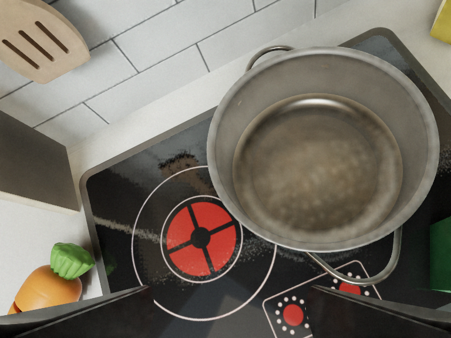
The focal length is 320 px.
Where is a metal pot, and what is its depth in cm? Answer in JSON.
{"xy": [345, 172], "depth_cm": 21.5}
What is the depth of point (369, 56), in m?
0.182
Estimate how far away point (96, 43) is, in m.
0.209
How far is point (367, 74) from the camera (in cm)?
19.0
